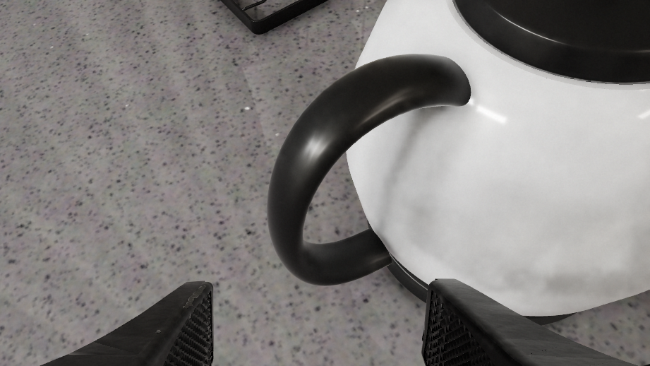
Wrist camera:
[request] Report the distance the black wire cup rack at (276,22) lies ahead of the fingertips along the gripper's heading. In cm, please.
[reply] Something like 32.6 cm.
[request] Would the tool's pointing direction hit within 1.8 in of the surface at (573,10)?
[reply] no
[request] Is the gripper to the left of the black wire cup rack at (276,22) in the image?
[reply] no
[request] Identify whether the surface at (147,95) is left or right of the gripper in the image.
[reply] The answer is left.
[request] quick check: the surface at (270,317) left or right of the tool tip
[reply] From what I can see, left.
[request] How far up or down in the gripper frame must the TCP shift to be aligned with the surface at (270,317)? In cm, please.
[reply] Move the gripper 8.2 cm down.
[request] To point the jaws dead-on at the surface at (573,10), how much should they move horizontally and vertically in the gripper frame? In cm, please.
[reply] To line the gripper up with the surface at (573,10) in its own frame, it should move 7.9 cm right and 7.5 cm up.
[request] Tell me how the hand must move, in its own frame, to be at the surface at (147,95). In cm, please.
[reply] The gripper should go 11.9 cm left, 3.1 cm up and 28.6 cm forward.
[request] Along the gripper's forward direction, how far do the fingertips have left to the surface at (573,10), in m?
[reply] About 0.050 m along the axis.
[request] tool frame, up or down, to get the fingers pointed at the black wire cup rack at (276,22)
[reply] Go up.
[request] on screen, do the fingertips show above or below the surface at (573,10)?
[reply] In the photo, the fingertips are below the surface at (573,10).
